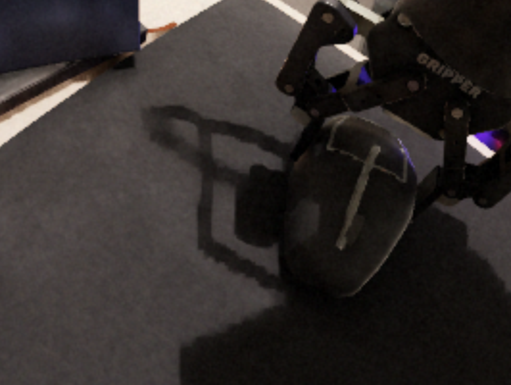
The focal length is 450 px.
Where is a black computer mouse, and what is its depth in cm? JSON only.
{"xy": [369, 214], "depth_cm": 22.6}
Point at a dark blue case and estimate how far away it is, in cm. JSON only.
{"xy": [18, 4], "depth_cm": 23.2}
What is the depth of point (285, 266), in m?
0.240
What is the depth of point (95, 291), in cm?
19.7
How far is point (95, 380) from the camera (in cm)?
17.1
